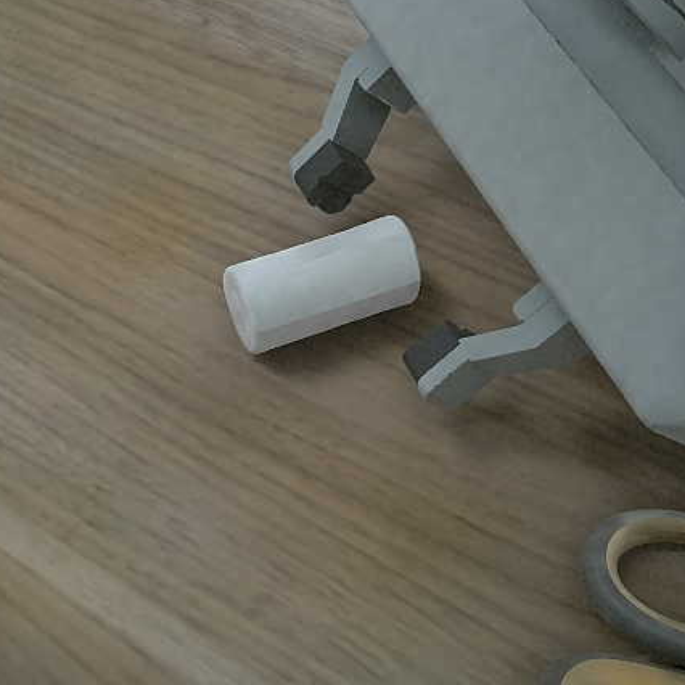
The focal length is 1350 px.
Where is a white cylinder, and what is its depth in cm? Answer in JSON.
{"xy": [320, 280], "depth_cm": 38.5}
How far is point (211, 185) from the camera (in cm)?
45.1
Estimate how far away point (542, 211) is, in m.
0.338
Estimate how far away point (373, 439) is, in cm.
39.1
